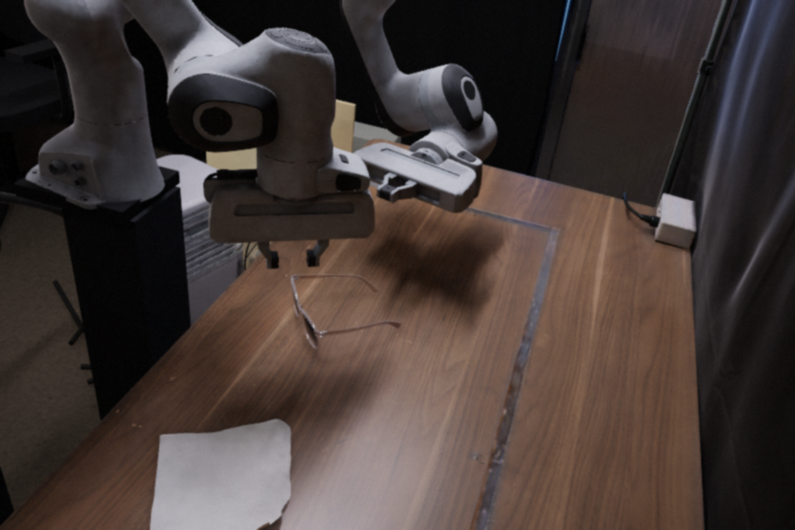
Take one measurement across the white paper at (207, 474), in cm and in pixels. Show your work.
Actual size ≈ 14.7 cm
Edges: (156, 474), (289, 474)
Apparent size = 289 - 156 = 133 px
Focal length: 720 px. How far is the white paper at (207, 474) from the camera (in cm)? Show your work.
Distance = focal length * actual size / apparent size = 720 * 14.7 / 133 = 79.6 cm
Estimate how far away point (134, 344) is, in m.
1.383
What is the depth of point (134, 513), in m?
0.769
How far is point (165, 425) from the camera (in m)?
0.873
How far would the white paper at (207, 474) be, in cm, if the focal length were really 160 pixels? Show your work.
Distance = focal length * actual size / apparent size = 160 * 14.7 / 133 = 17.7 cm
